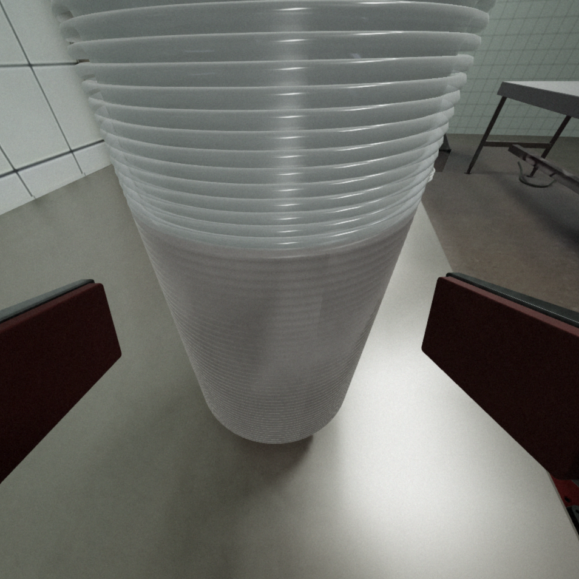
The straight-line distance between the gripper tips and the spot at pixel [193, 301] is 1.2 inches.
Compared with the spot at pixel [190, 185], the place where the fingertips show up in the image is lower.
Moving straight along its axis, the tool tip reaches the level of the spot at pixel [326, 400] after 1.5 inches.
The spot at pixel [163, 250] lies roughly 1.5 inches from the fingertips.
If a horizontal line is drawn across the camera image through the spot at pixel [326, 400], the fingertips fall above it.
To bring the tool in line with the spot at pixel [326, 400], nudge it right.
